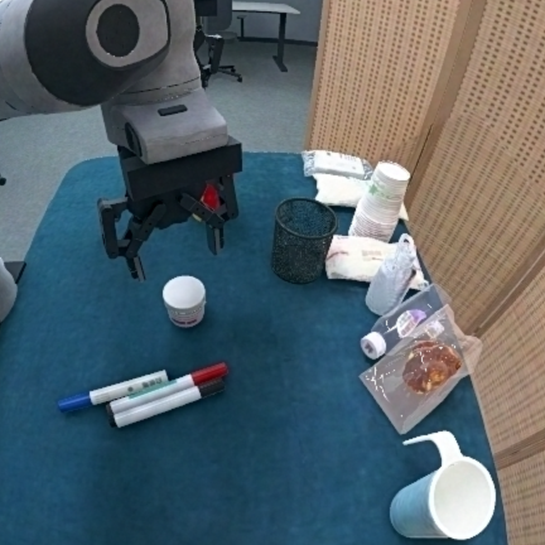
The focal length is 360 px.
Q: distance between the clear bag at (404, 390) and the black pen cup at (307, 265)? Estimated: 21.5 cm.
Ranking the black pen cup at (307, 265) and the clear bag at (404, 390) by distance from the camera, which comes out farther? The black pen cup, I'd say.
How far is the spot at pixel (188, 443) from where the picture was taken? It's roughly 36.2 cm from the lens.
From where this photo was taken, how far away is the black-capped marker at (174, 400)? Roughly 37.8 cm.
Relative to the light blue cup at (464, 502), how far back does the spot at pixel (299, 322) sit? Depth difference is 20.7 cm.
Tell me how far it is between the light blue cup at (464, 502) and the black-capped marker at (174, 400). That's roughly 34.5 cm.
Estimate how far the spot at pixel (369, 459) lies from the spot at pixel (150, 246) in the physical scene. Somewhere around 44.8 cm.
